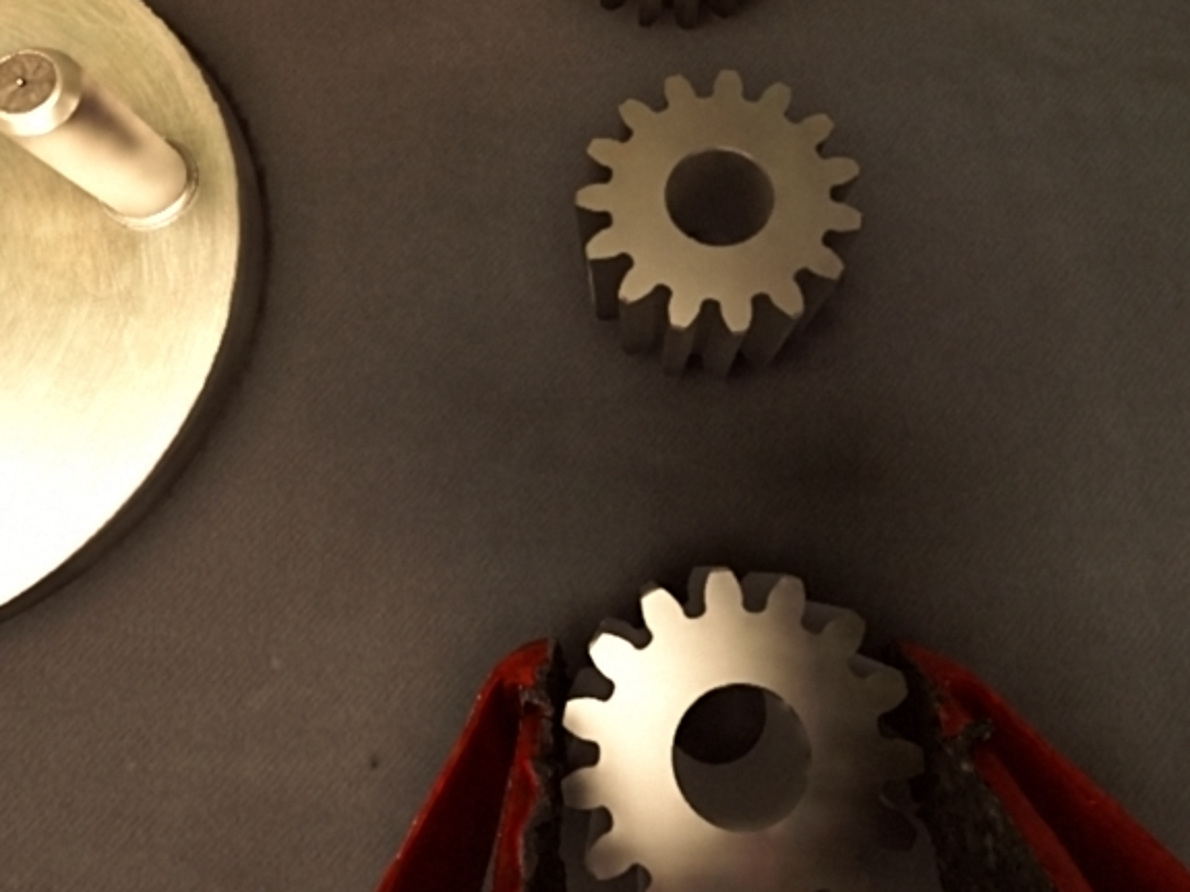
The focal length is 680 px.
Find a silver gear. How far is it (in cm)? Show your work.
Location: (642, 183)
Endpoints: (579, 232), (862, 218)
Span in the image = √((862 - 579)² + (232 - 218)²) = 283 px
Real span ≈ 4.2 cm
Depth = focal length · real span / span in the image = 680 · 4.2 / 283 = 10.1 cm
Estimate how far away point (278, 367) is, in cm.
12.1
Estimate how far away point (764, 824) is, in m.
0.076
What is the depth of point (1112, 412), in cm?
11.8
